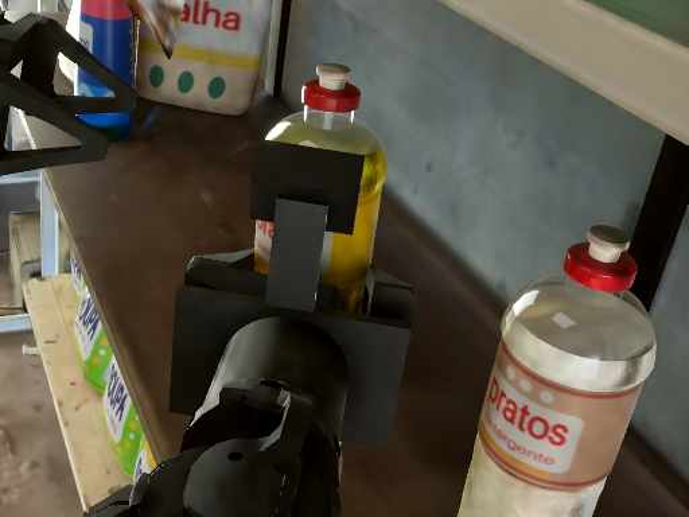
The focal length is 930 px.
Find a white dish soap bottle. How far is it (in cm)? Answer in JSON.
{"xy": [588, 403], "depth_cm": 37.0}
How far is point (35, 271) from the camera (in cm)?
205.3
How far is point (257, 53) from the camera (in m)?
1.04
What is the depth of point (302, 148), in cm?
36.9
